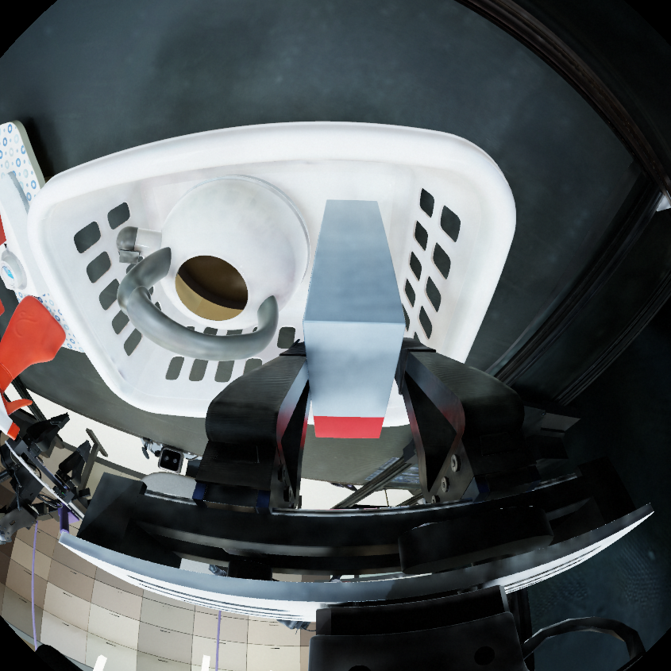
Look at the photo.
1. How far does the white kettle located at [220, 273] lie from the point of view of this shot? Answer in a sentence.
From where the picture was taken, the white kettle located at [220, 273] is about 0.254 meters away.
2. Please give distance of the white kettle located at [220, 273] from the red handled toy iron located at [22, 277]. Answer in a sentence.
distance from the white kettle located at [220, 273] to the red handled toy iron located at [22, 277] is roughly 0.219 meters
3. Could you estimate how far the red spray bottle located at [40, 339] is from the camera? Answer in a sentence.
Seen from the camera, the red spray bottle located at [40, 339] lies at a depth of 0.221 meters.
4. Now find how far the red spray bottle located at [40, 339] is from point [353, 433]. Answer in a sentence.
The estimated distance from the red spray bottle located at [40, 339] to point [353, 433] is 0.344 meters.
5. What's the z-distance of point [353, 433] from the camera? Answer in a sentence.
The range from the camera to point [353, 433] is 0.148 meters.
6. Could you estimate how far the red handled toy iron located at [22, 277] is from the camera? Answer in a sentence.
The distance between the camera and the red handled toy iron located at [22, 277] comes out to 0.180 meters.
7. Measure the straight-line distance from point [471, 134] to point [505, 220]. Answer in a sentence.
Point [471, 134] and point [505, 220] sit about 0.123 meters from each other.
